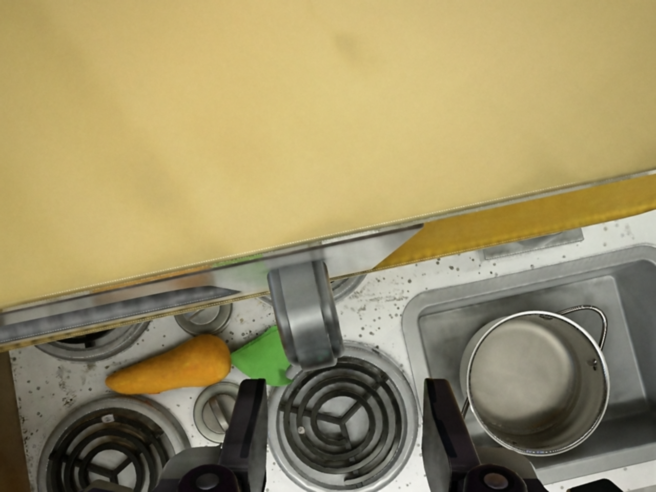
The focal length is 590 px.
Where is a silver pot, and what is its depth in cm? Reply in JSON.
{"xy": [503, 376], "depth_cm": 59.5}
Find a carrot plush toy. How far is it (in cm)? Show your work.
Position in the image: (197, 357)
Edge pixels: (193, 337), (199, 387)
Apparent size = √((199 − 193)² + (387 − 337)²) = 50 px
True size ≈ 4.3 cm
Depth = focal length × true size ÷ apparent size = 590 × 4.3 ÷ 50 = 50.7 cm
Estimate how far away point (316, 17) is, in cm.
12.4
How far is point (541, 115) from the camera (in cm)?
12.2
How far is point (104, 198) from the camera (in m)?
0.120
